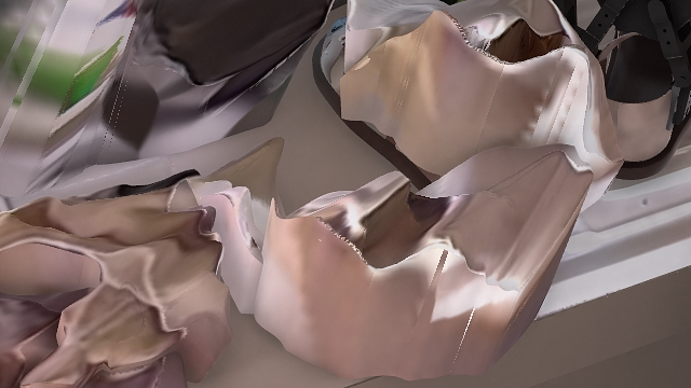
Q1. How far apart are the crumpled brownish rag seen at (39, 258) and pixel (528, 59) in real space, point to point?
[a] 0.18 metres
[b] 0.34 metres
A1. b

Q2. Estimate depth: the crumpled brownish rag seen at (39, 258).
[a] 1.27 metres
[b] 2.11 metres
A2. a

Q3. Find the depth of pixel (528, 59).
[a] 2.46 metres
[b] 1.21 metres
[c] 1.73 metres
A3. b

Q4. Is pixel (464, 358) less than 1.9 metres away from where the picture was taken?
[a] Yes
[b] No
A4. a

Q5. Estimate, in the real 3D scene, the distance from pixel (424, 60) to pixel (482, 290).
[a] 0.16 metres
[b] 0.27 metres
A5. a

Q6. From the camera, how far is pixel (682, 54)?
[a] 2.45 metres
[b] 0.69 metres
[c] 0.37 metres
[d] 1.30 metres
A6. d

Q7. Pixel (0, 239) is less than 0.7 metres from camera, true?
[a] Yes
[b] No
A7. b

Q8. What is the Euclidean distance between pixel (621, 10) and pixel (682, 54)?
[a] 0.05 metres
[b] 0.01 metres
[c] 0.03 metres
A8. a

